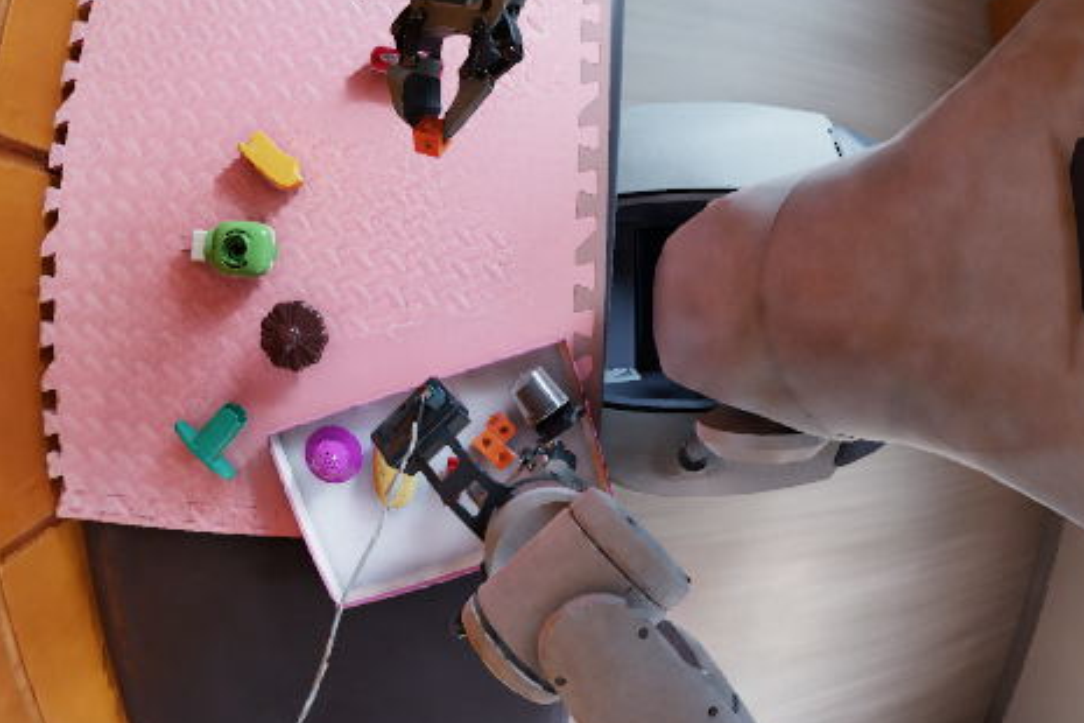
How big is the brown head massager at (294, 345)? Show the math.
Physical size ~ 6.6 cm
Edge pixels: (294, 300), (294, 373)
Size in pixels = 373 - 300 = 73 px
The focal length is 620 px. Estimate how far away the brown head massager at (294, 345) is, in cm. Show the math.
Distance from the camera = focal length * physical size / size in pixels = 620 * 6.6 / 73 = 56.1 cm
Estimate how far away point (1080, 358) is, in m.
0.167
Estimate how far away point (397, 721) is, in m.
0.604
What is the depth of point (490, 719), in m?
0.631
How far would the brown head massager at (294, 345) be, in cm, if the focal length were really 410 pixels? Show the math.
Distance from the camera = focal length * physical size / size in pixels = 410 * 6.6 / 73 = 37.1 cm
